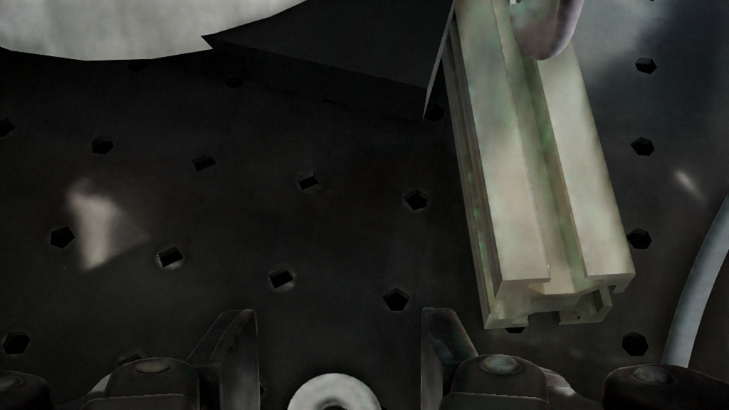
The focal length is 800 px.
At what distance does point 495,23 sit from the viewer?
0.179 meters

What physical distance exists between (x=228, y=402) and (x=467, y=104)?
0.277 feet

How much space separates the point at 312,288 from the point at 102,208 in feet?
0.172

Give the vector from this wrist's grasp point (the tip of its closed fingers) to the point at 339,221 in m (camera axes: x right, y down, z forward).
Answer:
(-0.001, -0.026, 0.030)

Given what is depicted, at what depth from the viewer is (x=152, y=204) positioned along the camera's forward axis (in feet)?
0.601

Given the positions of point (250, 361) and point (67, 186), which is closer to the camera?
point (250, 361)

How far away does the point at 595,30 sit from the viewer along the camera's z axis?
20.9 cm

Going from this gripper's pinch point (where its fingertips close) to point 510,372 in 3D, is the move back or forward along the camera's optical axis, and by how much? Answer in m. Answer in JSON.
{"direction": "back", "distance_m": 0.048}

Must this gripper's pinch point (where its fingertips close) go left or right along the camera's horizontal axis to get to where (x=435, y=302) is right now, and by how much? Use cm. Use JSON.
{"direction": "right", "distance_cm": 2.0}

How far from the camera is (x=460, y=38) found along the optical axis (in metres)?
0.177

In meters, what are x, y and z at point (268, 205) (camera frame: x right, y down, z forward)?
(-0.022, 0.000, 0.183)

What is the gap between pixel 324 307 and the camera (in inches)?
6.74

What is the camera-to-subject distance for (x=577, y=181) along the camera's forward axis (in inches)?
6.22

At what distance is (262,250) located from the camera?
0.583 feet

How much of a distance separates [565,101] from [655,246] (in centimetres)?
4.0

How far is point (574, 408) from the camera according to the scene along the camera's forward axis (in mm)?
104

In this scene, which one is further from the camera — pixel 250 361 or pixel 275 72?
pixel 275 72

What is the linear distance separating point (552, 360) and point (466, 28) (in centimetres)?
7.5

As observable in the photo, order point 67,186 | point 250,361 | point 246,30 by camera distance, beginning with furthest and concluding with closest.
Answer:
point 67,186 → point 246,30 → point 250,361

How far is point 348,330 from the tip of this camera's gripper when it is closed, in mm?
17

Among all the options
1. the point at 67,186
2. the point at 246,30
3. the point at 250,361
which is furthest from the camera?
the point at 67,186

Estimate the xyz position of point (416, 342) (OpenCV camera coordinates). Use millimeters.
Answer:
(11, 29, 167)

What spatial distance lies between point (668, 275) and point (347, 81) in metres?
0.082

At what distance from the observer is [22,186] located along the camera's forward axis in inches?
7.30

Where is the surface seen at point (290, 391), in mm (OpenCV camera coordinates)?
(-15, 38, 162)

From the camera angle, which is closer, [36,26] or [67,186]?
[36,26]

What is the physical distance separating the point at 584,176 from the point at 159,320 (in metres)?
0.093
